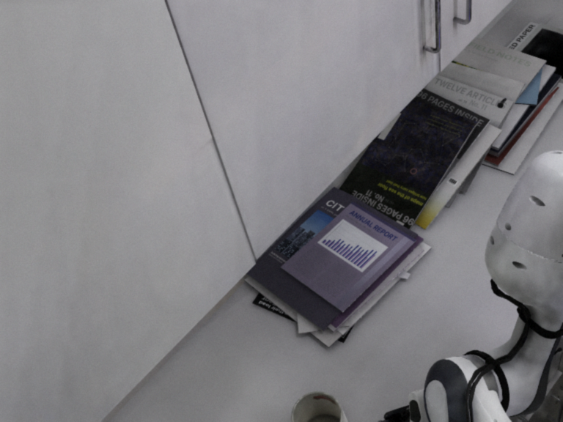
Tell me if the grey magazine at (470,75) is beyond 3.1 m from the camera. Answer yes or no.
=> No
How far back from the lens is the purple magazine at (333,265)? I need it in m. Tell me briefly.
=> The purple magazine at (333,265) has a depth from the camera of 1.52 m.
In this photo, does the white magazine at (512,157) lie less than 3.9 m from the point the shot was taken from? Answer yes or no.
=> Yes
How far off is the spot at (352,354) from whoever took this picture? I need it in m. Tell me briefly.
=> From the viewpoint of this photo, the spot at (352,354) is 1.42 m away.
Please report the distance between the lens and the spot at (34,314). I need it in m. Tell me briefly.
=> The distance between the lens and the spot at (34,314) is 0.73 m.
